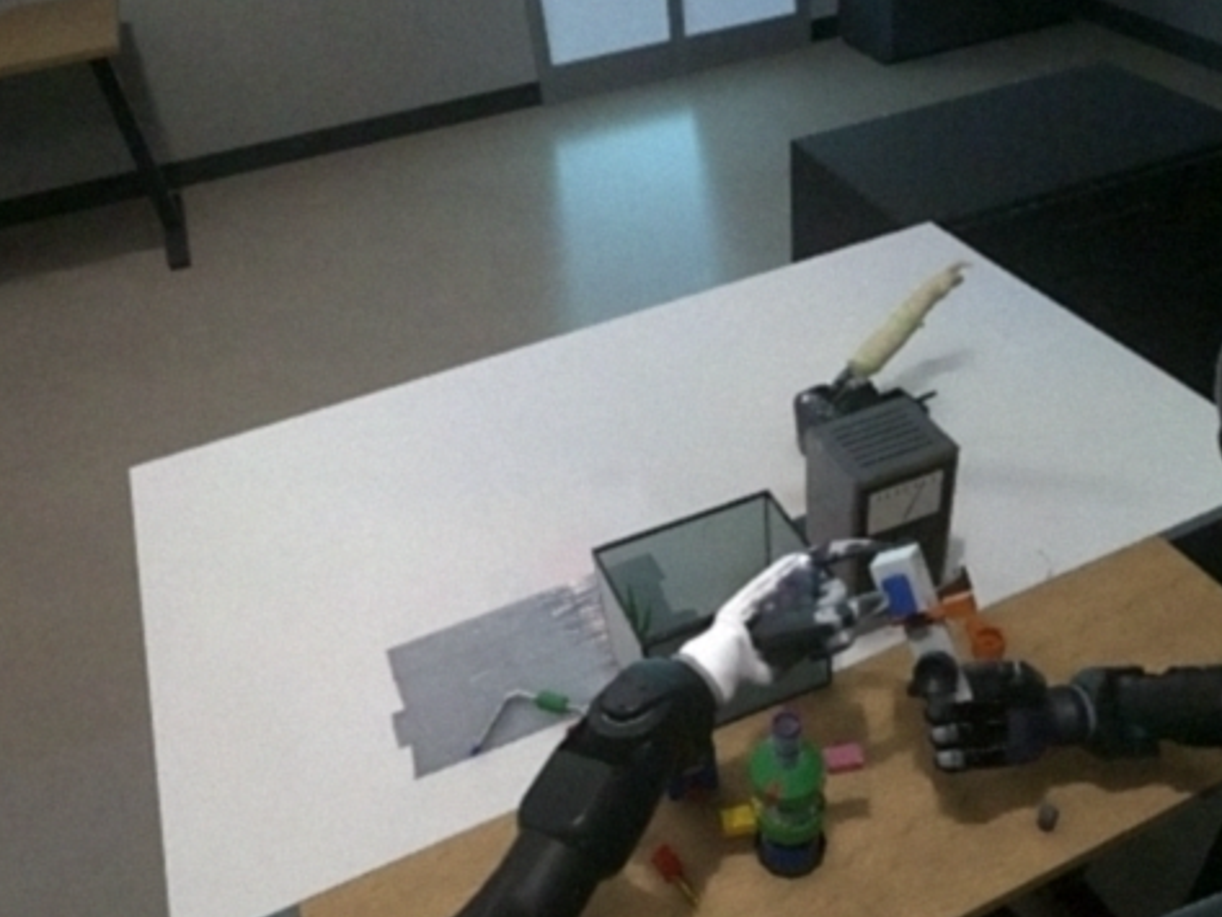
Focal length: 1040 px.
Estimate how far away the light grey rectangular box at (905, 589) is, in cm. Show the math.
Physical span ≈ 5.1 cm
Endpoints: (893, 550), (913, 612)
Apparent span = √((913 − 893)² + (612 − 550)²) = 65 px
Distance = focal length × physical span / apparent span = 1040 × 5.1 / 65 = 81.6 cm
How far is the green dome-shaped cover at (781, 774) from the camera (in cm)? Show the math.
Physical span ≈ 6.3 cm
Endpoints: (749, 774), (826, 774)
Apparent span = 826 − 749 = 77 px
Distance = focal length × physical span / apparent span = 1040 × 6.3 / 77 = 85.1 cm
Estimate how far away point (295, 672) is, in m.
1.153
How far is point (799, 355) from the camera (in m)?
1.538
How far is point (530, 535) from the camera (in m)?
1.290
